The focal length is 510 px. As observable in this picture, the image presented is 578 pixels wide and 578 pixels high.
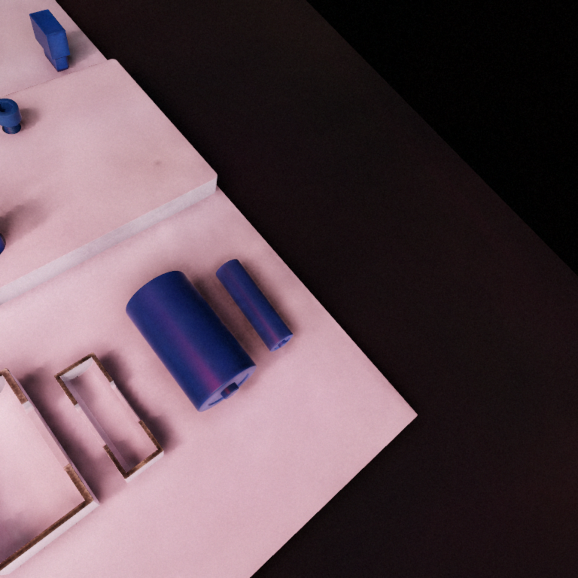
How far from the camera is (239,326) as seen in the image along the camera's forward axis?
0.862 feet

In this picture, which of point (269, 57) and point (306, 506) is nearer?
point (306, 506)

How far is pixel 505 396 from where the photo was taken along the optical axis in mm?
283

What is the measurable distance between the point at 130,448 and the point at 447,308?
19.0 centimetres

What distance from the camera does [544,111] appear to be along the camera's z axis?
97.9 cm

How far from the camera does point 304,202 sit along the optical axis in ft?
1.036

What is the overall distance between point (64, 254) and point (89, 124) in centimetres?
8.4

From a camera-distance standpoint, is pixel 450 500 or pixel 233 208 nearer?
pixel 450 500

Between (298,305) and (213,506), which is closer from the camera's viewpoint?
(213,506)

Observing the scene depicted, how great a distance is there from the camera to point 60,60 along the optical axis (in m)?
0.309

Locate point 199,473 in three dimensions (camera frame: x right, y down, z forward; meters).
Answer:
(-0.040, 0.082, 0.227)

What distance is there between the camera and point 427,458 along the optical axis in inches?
10.15

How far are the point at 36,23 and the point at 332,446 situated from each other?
287mm

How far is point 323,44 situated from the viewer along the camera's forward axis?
39.0 centimetres

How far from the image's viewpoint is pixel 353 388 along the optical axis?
0.853 ft

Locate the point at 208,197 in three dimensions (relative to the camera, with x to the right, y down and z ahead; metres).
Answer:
(-0.046, -0.053, 0.295)

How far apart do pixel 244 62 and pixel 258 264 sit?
167 millimetres

